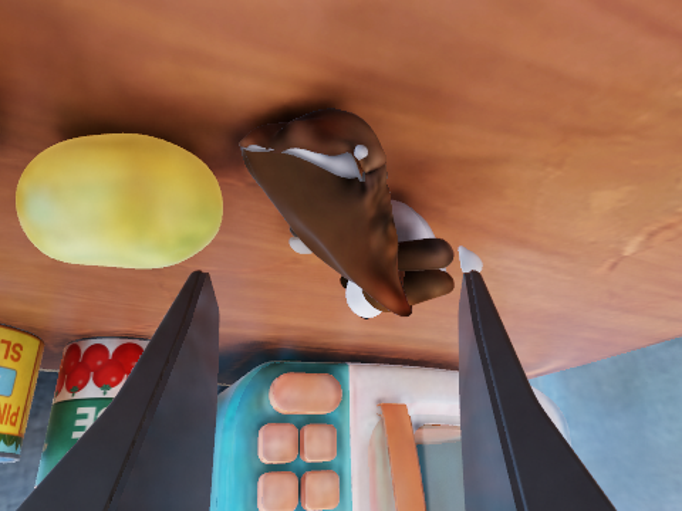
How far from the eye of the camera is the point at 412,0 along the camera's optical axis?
4.14 inches

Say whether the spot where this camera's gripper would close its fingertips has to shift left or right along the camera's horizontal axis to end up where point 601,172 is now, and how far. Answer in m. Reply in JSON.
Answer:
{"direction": "right", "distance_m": 0.074}

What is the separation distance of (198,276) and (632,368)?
41.9 cm

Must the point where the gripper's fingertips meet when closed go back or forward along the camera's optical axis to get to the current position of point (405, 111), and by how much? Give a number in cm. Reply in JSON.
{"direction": "forward", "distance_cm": 2.6}

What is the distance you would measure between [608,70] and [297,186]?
0.240 ft

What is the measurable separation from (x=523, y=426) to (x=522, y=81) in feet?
0.26

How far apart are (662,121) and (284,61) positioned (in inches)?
3.63

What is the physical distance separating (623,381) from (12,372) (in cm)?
40.8

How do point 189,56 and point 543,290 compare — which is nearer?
point 189,56

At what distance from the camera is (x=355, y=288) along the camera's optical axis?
0.17 m

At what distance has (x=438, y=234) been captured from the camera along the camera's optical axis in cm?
19.2

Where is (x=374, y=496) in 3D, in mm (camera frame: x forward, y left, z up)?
(294, -17, -124)

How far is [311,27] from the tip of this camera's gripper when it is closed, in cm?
5.2

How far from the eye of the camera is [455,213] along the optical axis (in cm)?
17.8

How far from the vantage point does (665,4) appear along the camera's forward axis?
10.4 centimetres

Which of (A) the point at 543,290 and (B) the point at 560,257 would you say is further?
(A) the point at 543,290

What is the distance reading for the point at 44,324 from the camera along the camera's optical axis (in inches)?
10.93

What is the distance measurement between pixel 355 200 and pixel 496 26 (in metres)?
0.04

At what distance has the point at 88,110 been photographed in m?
0.14

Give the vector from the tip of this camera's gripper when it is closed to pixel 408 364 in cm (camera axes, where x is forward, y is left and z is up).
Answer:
(24.3, -4.2, -6.0)

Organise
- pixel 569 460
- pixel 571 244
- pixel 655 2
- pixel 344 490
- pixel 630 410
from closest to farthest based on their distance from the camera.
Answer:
1. pixel 569 460
2. pixel 655 2
3. pixel 571 244
4. pixel 344 490
5. pixel 630 410

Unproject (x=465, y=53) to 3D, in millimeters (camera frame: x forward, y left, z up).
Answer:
(117, -26, 42)

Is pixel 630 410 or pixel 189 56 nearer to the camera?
pixel 189 56

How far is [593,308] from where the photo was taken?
0.26 metres

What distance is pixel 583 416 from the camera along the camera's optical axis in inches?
18.34

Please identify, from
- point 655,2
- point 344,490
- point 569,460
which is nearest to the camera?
point 569,460

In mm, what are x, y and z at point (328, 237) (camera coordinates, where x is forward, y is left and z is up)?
(138, 3, 4)
